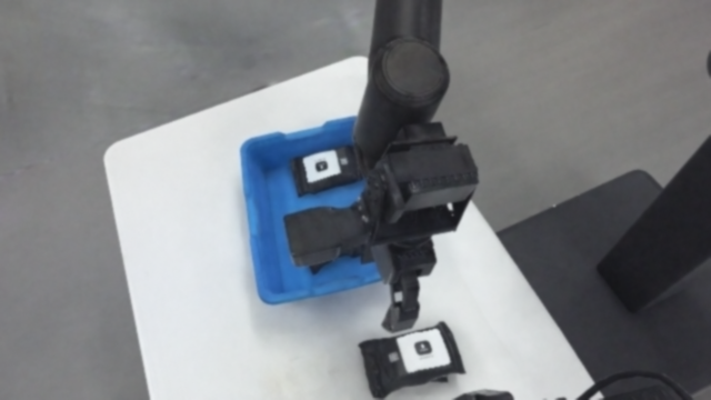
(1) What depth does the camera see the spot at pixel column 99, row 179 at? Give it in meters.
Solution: About 1.89 metres
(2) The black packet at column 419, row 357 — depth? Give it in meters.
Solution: About 0.66 metres
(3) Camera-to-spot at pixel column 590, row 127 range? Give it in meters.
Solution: About 1.85 metres
